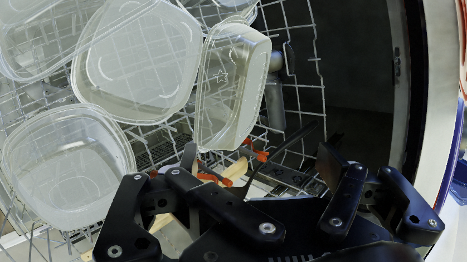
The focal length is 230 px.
| vertical end effector jog to the clear container at (224, 93) in wrist frame (millimetres; count down as positive) | -14 |
| the black utensil at (295, 137) ahead of fingertips along the tool axis (millimetres) | 252 |
| the dish rack at (282, 61) forward offset from the fingertips along the gripper's pointing direction (millimetres) | 273 |
| tool-frame planar TCP move to the dish rack at (282, 61) (millimetres; count right and down as positive) | [93, -50] |
| pre-approach end effector alignment for the surface at (394, 99) (millimetres; count right and down as positive) | [221, -21] |
